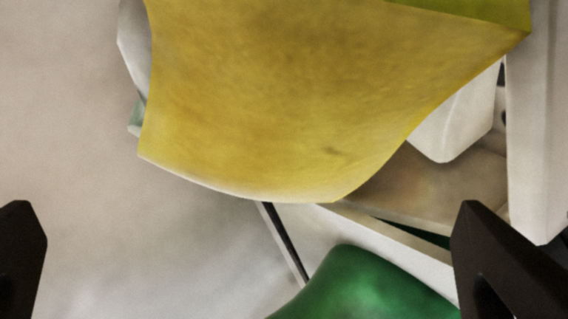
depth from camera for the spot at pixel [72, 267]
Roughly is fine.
~20 centimeters

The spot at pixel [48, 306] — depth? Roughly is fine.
~21 centimeters

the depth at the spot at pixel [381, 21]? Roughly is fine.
~9 centimeters

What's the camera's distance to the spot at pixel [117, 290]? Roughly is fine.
~22 centimeters

